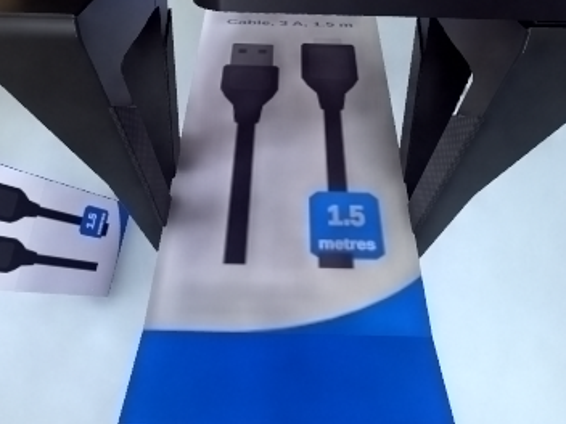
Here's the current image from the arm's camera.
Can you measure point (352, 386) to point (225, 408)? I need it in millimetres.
25
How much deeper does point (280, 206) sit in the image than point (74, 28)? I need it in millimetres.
56
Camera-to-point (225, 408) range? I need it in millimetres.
101
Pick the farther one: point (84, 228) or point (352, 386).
point (84, 228)
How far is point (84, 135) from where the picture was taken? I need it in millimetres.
101
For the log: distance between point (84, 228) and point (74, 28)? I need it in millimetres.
258
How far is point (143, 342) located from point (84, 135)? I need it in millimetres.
44
